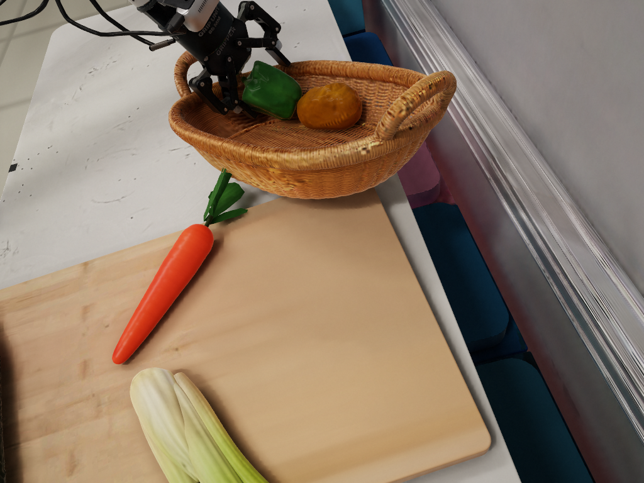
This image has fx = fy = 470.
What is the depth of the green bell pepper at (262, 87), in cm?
70.9
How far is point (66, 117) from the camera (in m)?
0.848
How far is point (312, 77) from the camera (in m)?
0.708
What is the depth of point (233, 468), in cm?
40.8
